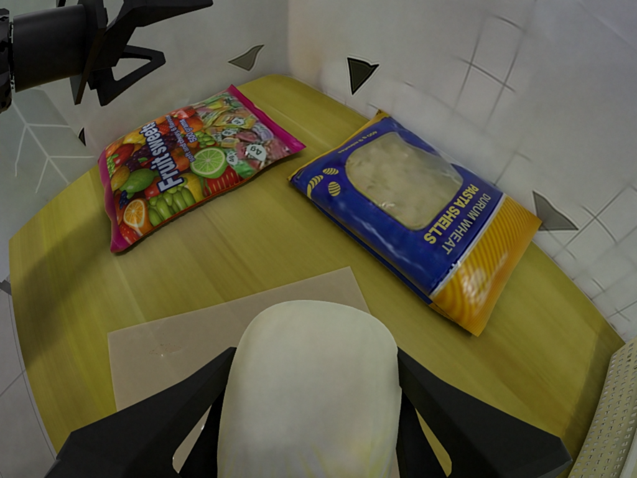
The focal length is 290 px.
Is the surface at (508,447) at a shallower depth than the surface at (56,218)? yes
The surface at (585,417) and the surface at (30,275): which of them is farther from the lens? surface at (30,275)
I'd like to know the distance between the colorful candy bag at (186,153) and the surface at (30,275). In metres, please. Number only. 0.294
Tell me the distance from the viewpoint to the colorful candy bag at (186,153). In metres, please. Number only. 0.310
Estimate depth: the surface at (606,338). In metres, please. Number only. 0.229
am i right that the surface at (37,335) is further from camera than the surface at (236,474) yes
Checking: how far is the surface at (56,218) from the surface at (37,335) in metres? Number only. 0.180
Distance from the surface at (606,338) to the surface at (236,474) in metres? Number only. 0.446
